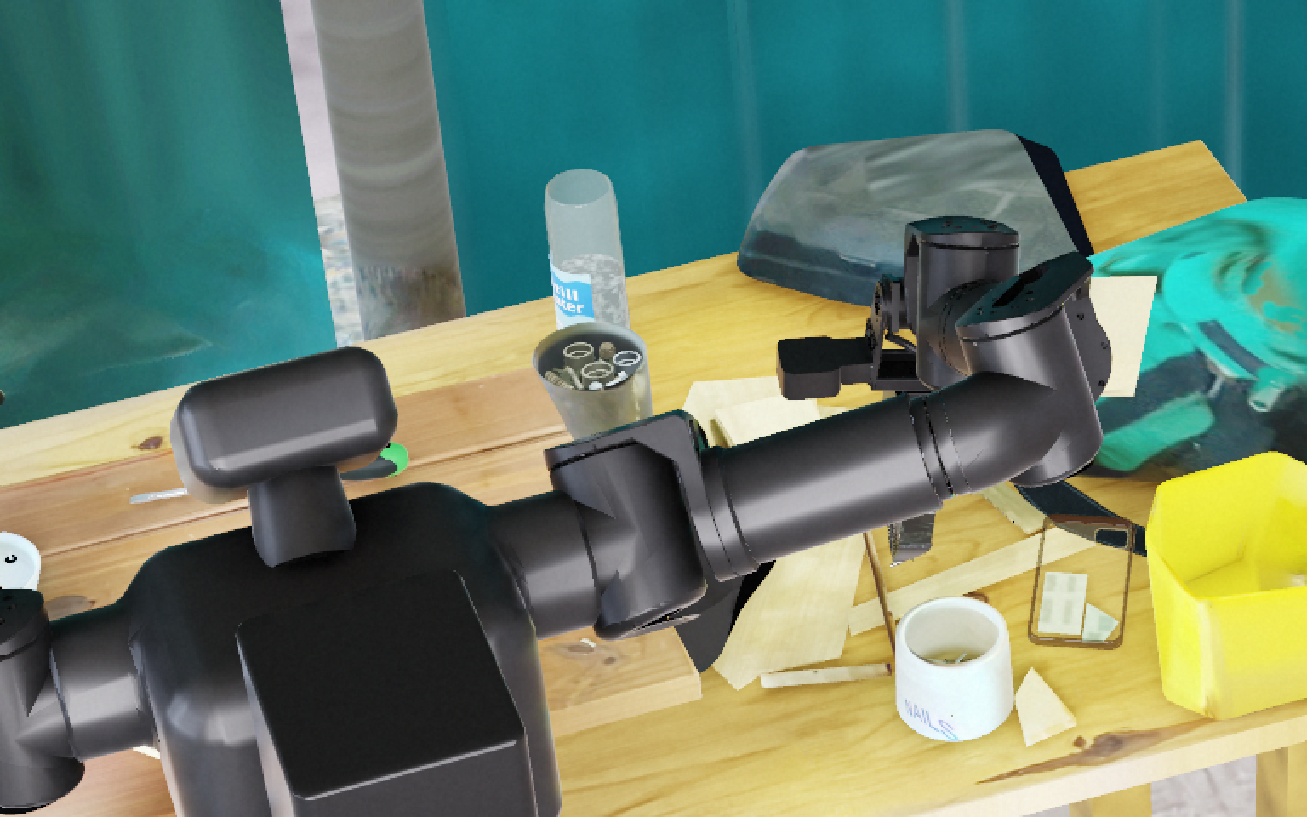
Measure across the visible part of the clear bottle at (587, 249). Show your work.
True size ≈ 6.8 cm
Edge pixels: (550, 254), (621, 246)
Size in the image = sqrt((621 - 550)^2 + (254 - 246)^2) = 71 px
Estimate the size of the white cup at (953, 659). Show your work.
True size ≈ 12.4 cm
Edge pixels: (950, 595), (957, 740)
Size in the image = sqrt((957 - 950)^2 + (740 - 595)^2) = 145 px
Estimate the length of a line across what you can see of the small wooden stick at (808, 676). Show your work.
True size ≈ 11.3 cm
Edge pixels: (761, 681), (891, 669)
Size in the image = sqrt((891 - 761)^2 + (681 - 669)^2) = 131 px
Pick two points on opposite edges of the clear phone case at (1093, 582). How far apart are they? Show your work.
True size ≈ 8.5 cm
Edge pixels: (1034, 576), (1129, 587)
Size in the image = sqrt((1129 - 1034)^2 + (587 - 576)^2) = 96 px
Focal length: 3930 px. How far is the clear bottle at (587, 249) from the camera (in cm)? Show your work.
Depth = focal length * true size / size in the image = 3930 * 6.8 / 71 = 376.4 cm
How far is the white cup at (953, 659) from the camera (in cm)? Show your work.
Depth = focal length * true size / size in the image = 3930 * 12.4 / 145 = 336.1 cm
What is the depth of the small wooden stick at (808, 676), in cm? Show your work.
Depth = focal length * true size / size in the image = 3930 * 11.3 / 131 = 339.0 cm
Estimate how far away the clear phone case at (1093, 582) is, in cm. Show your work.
Depth = focal length * true size / size in the image = 3930 * 8.5 / 96 = 348.0 cm
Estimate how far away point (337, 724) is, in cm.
242.8
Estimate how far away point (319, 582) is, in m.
2.66
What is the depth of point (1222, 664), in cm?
328.7
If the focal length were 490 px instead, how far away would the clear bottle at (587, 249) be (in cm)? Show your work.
Depth = focal length * true size / size in the image = 490 * 6.8 / 71 = 46.9 cm
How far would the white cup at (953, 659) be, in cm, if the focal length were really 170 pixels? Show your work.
Depth = focal length * true size / size in the image = 170 * 12.4 / 145 = 14.5 cm
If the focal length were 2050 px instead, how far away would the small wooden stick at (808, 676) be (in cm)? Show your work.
Depth = focal length * true size / size in the image = 2050 * 11.3 / 131 = 176.8 cm
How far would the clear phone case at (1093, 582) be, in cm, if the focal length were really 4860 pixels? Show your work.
Depth = focal length * true size / size in the image = 4860 * 8.5 / 96 = 430.3 cm
